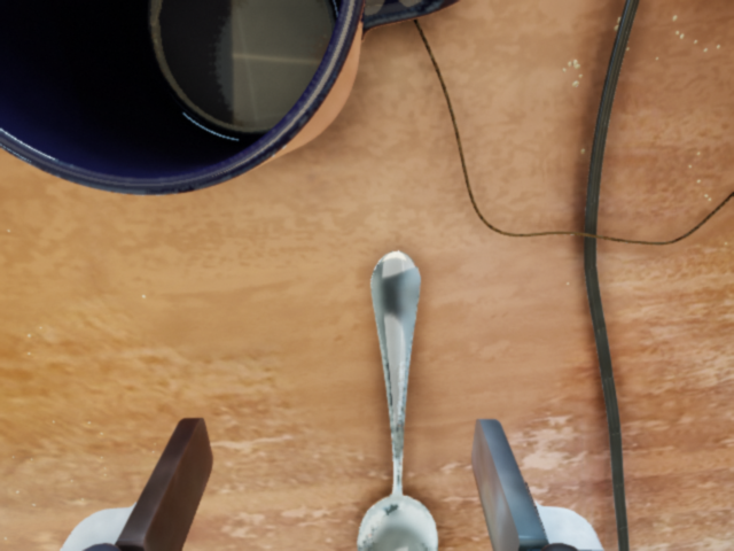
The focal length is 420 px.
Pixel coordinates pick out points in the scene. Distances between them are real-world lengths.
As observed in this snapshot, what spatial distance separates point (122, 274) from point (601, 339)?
219mm

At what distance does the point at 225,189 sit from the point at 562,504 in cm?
24.2

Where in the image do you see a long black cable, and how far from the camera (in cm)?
[613, 432], 21.0 cm

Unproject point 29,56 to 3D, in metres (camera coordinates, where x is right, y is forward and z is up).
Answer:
(-0.076, 0.095, 0.049)

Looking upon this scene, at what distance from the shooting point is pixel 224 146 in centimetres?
14.9

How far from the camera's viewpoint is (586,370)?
0.682 ft

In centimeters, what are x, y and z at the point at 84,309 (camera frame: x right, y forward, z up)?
(-12.7, 19.1, -1.5)

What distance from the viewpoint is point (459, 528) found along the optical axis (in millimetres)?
241

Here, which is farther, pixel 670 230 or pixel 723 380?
pixel 723 380

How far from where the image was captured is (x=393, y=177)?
0.572 feet

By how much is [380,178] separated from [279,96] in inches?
1.94

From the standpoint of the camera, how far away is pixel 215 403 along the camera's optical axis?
0.21 metres

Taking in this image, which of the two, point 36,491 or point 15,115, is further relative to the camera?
point 36,491

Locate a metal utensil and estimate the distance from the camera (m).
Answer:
(393, 289), 0.187 m

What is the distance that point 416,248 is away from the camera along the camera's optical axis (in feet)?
0.61

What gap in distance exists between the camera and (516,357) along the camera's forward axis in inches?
8.05

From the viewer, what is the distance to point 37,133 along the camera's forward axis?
3.17 inches

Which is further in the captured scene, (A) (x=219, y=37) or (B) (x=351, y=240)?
(B) (x=351, y=240)

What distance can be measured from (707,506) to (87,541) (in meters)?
0.30
